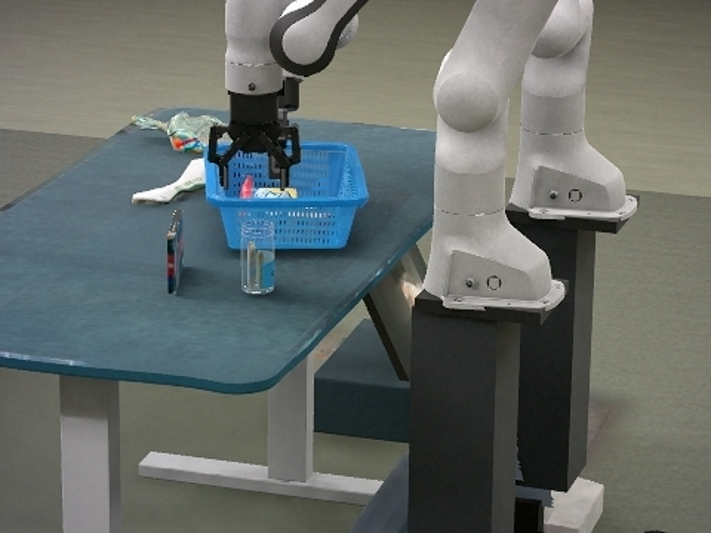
the surface at (316, 178) depth estimate = 4.40 metres
closest to lens, the light green dustpan at pixel (193, 139) or the thin flat box at pixel (172, 287) = the thin flat box
d(the white packet at pixel (184, 187), the surface at (316, 178)) = 0.24 metres
lens-to-clear jar at pixel (261, 259) distance = 3.91 metres
larger camera distance the surface at (274, 438) or the surface at (488, 92) = the surface at (274, 438)
